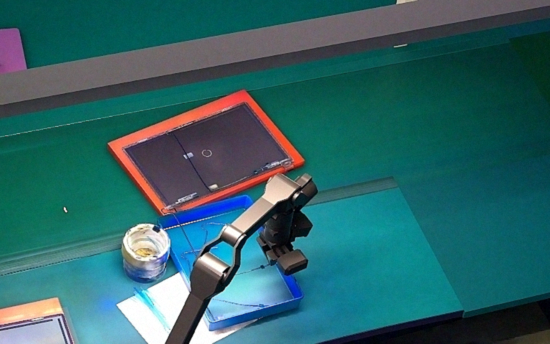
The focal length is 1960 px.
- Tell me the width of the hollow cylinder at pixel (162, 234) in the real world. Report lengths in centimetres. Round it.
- 11 cm.
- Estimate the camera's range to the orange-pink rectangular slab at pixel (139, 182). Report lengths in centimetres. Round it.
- 473 cm.
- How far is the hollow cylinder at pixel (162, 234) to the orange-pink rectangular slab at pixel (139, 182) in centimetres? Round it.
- 24 cm.
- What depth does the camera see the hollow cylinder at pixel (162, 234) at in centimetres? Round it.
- 453 cm.
